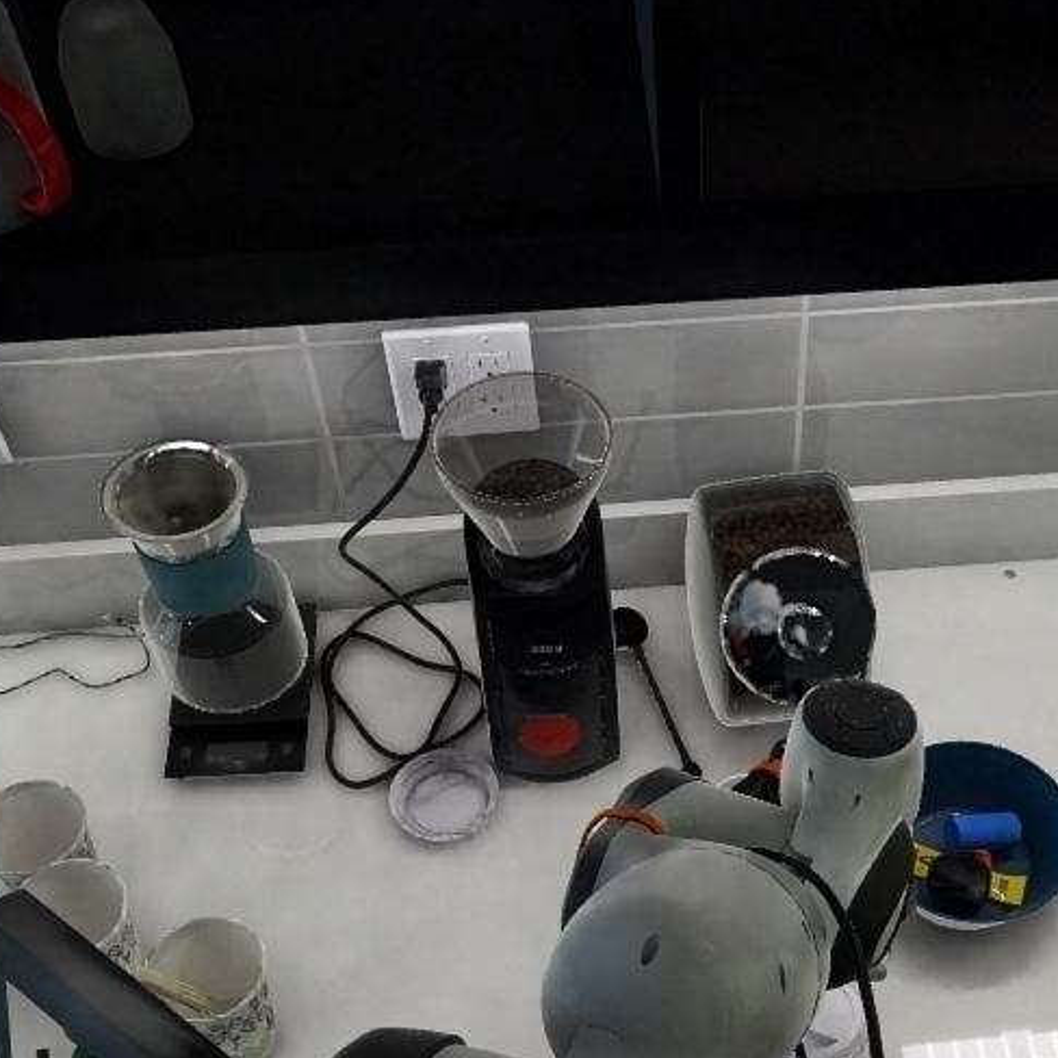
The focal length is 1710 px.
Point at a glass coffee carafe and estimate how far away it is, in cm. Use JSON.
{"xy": [217, 586], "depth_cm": 139.6}
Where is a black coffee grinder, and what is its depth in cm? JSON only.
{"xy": [549, 551], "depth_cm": 132.4}
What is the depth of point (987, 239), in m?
0.926
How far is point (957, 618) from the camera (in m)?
1.606
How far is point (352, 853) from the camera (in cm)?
145.4
